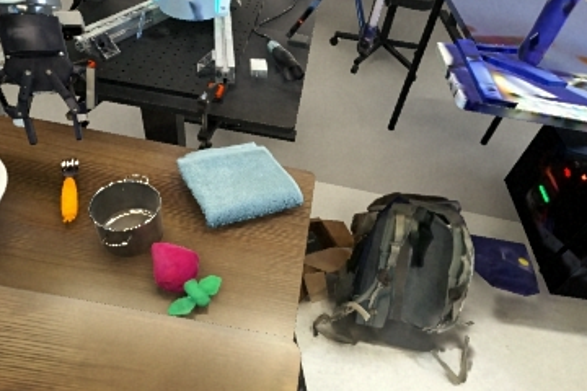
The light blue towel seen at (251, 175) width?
6.6 in.
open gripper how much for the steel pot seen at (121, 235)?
3.9 in.
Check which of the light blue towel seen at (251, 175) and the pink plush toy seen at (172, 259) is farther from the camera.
The light blue towel.
